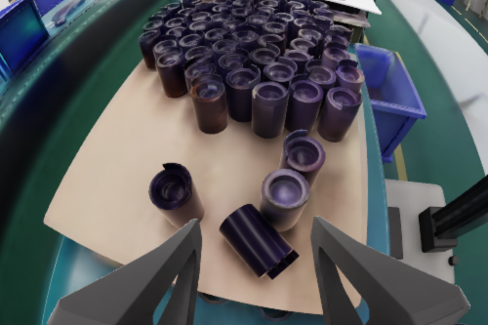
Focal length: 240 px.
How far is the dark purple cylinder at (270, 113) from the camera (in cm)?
21.4
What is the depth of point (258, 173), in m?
0.205
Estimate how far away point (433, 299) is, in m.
0.037
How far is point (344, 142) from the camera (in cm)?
22.1
